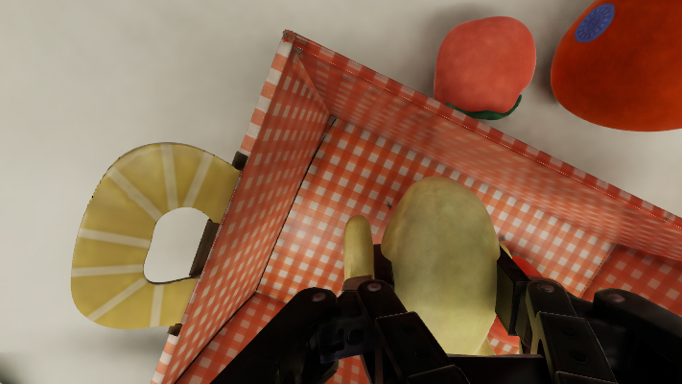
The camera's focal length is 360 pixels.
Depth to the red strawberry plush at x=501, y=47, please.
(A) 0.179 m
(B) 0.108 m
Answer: (A)
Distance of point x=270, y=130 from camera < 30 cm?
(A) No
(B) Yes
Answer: (B)
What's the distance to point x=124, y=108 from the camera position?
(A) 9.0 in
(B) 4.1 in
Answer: (A)
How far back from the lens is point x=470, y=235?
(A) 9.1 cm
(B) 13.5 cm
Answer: (B)
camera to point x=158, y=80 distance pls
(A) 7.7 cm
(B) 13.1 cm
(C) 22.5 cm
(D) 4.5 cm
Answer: (C)
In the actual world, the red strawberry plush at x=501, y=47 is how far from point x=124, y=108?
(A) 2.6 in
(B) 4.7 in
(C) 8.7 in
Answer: (C)
